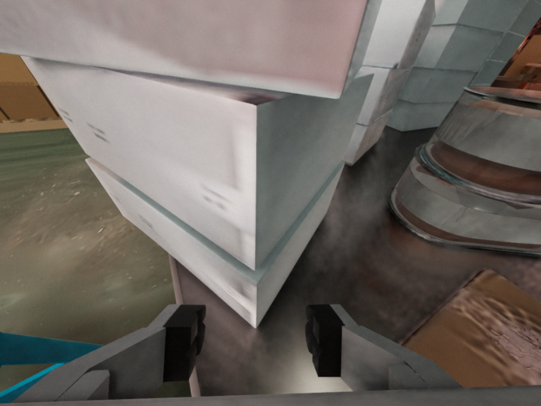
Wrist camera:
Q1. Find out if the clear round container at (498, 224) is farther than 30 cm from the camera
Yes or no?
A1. no

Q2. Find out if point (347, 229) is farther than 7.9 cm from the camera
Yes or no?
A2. yes

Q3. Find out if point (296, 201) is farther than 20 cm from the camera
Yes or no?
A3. no

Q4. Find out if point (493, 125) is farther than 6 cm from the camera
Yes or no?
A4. yes

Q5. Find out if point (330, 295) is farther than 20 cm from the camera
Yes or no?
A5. no

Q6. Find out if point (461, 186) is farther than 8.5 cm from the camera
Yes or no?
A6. yes

